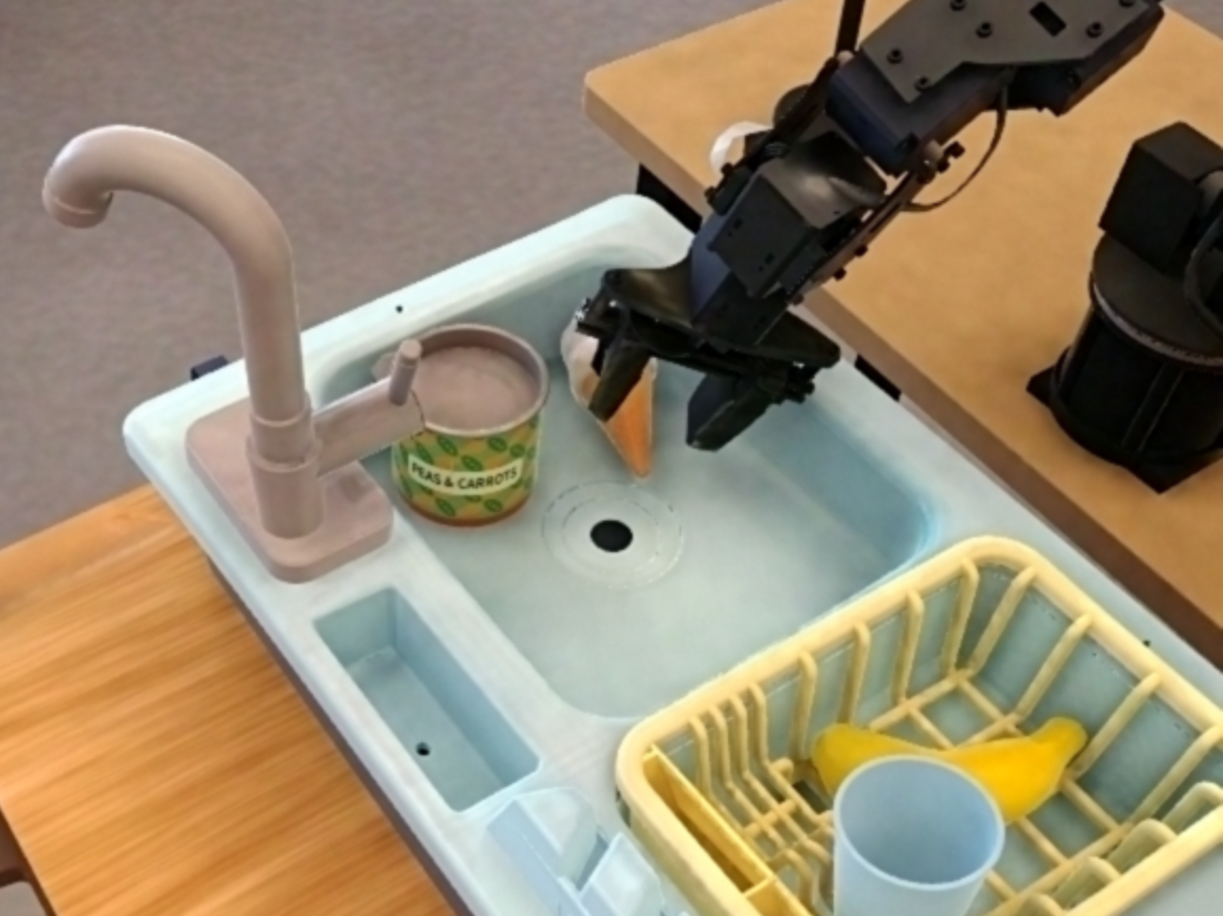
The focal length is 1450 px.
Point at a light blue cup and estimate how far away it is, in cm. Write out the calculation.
Pixel: (934, 811)
Endpoints: (833, 870), (989, 870)
Span in pixels = 989 − 833 = 156 px
Real span ≈ 4.6 cm
Distance = focal length × real span / span in pixels = 1450 × 4.6 / 156 = 42.8 cm
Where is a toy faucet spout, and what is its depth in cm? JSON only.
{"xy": [96, 155], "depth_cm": 43.5}
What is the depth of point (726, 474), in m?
0.637
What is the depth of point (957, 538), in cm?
54.2
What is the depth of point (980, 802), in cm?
42.9
